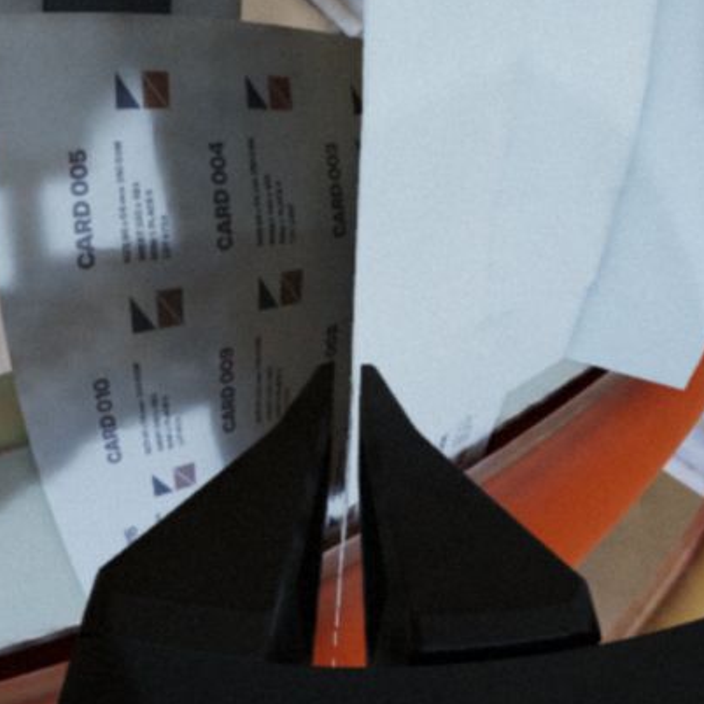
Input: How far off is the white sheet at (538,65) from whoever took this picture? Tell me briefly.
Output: From the lens, the white sheet at (538,65) is about 230 mm away.
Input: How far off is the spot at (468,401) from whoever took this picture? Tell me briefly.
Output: From the lens, the spot at (468,401) is about 359 mm away.
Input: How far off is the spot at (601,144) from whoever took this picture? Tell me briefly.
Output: From the lens, the spot at (601,144) is about 285 mm away.
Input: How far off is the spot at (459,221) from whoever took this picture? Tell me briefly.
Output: From the lens, the spot at (459,221) is about 253 mm away.
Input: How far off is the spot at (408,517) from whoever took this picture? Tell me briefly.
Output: From the lens, the spot at (408,517) is about 58 mm away.
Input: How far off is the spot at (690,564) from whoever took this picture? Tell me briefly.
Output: From the lens, the spot at (690,564) is about 410 mm away.
